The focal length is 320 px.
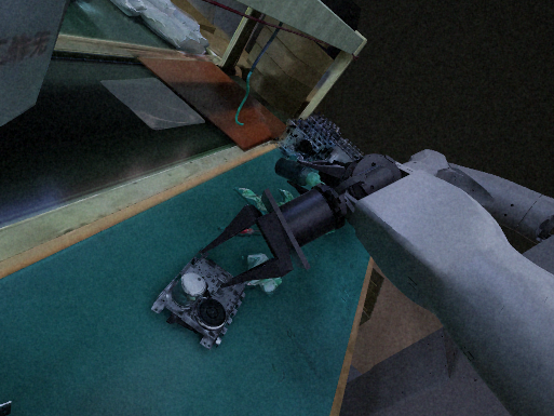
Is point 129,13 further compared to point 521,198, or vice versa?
point 129,13

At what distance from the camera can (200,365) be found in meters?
0.349

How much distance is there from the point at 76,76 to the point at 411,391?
39.23 inches

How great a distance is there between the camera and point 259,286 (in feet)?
1.602

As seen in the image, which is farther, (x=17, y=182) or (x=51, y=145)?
(x=51, y=145)

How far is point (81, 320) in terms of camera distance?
31.3 cm

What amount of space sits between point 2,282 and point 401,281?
1.271 feet

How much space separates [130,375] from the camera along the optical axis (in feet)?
0.994

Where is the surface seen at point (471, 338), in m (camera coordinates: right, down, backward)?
(0.155, 0.105, -0.246)

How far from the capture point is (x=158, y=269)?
406 mm

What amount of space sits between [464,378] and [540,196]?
530 mm

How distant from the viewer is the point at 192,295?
34.8cm

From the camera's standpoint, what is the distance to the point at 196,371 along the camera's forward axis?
0.342 metres

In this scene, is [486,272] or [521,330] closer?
[521,330]

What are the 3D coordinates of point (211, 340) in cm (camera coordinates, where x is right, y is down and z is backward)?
(-7.7, 15.6, -36.4)

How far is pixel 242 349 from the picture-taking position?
395 mm

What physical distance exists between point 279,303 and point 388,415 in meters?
0.562
